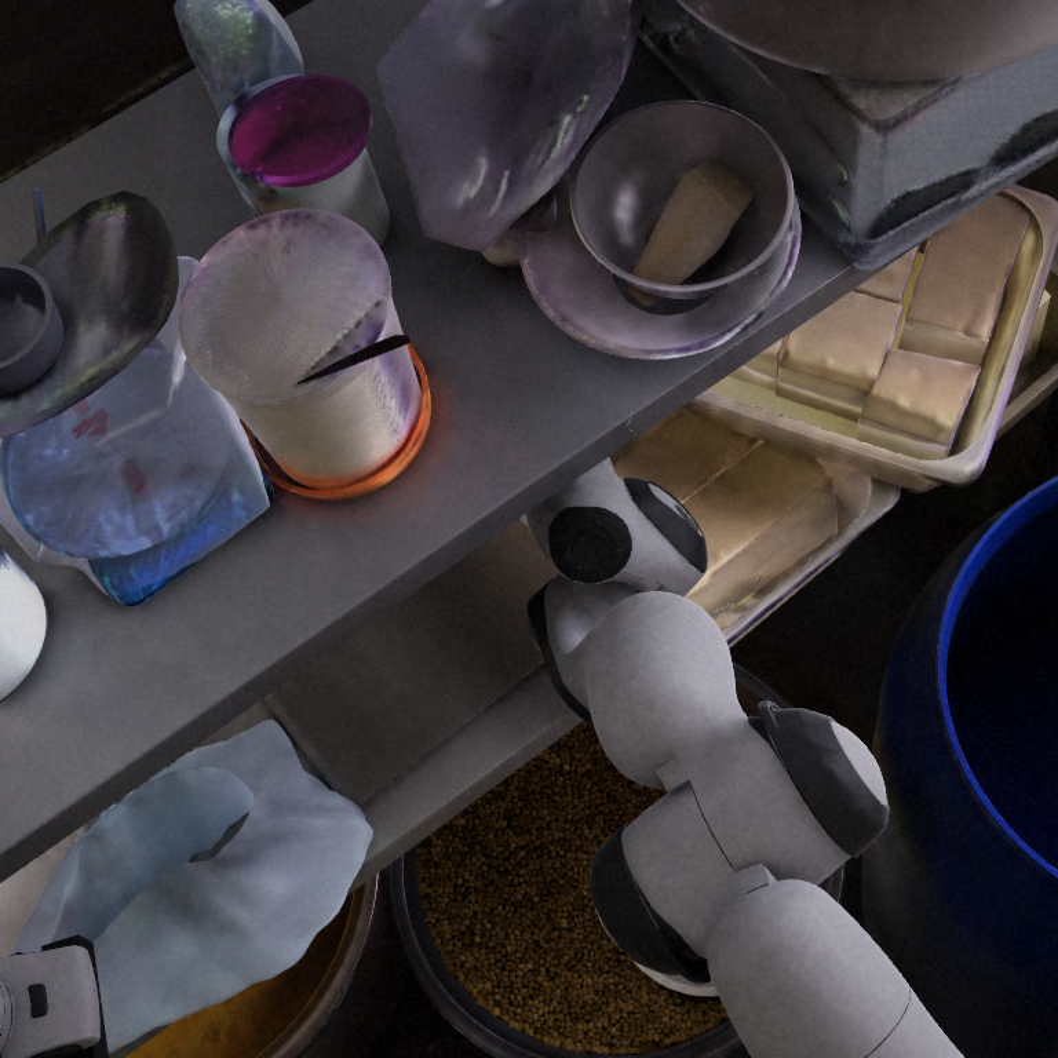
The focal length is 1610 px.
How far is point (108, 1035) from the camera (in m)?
1.450
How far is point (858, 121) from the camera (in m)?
1.186
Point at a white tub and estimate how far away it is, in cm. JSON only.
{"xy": [309, 327], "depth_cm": 108.0}
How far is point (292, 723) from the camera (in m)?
1.612
